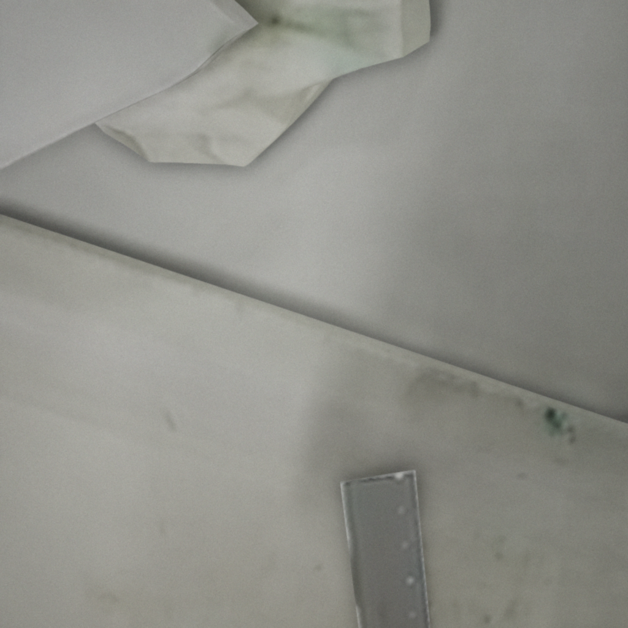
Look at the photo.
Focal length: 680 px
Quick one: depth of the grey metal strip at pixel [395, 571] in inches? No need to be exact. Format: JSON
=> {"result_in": 5}
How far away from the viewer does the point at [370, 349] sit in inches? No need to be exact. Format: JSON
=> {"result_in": 5}
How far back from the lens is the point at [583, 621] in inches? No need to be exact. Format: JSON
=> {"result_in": 6}
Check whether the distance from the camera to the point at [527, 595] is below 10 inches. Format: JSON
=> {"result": true}
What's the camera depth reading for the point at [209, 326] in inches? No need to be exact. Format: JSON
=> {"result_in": 5}
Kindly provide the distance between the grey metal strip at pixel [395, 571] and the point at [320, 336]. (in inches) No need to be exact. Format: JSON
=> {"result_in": 2}
